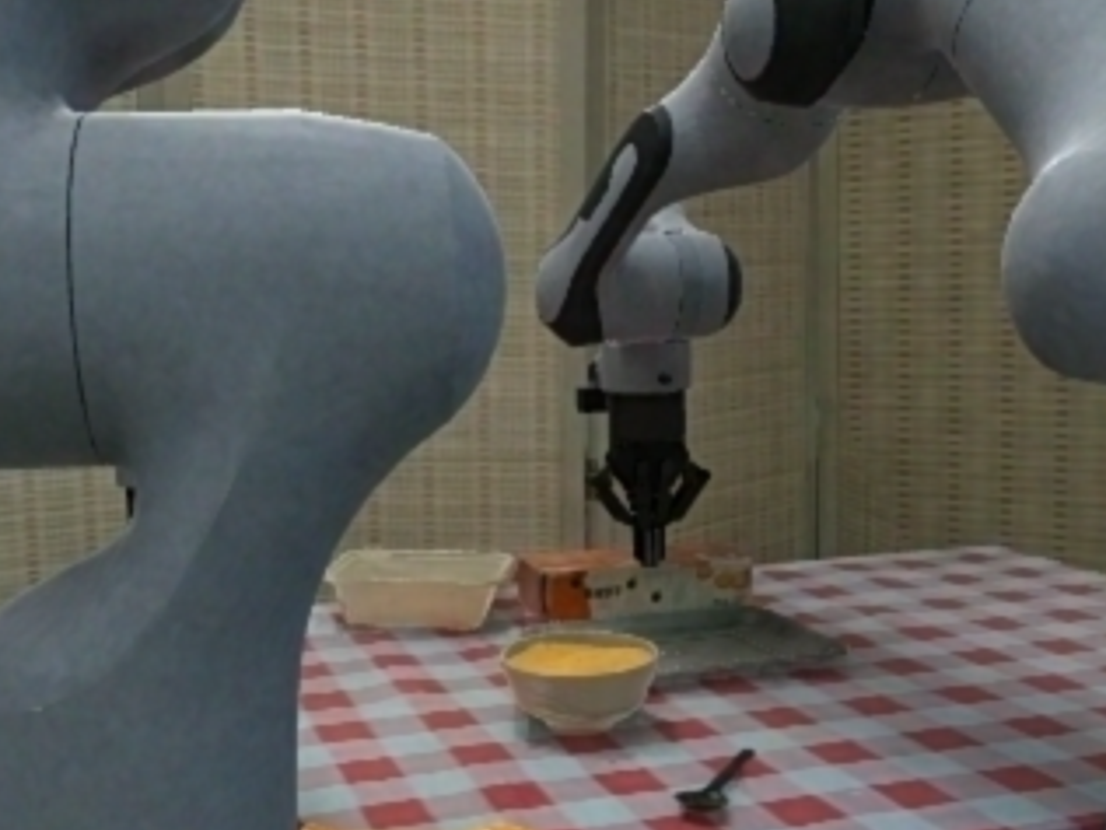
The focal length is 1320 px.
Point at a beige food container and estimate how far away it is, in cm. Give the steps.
Position in the image: (390, 604)
Endpoints: (332, 584), (496, 591)
Apparent size = √((496 - 332)² + (591 - 584)²) = 164 px
Physical size ≈ 16.1 cm
Distance = focal length · physical size / apparent size = 1320 · 16.1 / 164 = 129.6 cm
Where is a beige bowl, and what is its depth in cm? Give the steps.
Position in the image: (565, 698)
Endpoints: (508, 682), (650, 682)
Apparent size = 650 - 508 = 142 px
Physical size ≈ 10.3 cm
Distance = focal length · physical size / apparent size = 1320 · 10.3 / 142 = 95.7 cm
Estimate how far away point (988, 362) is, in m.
1.759
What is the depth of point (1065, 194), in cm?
53.1
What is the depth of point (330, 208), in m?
0.376
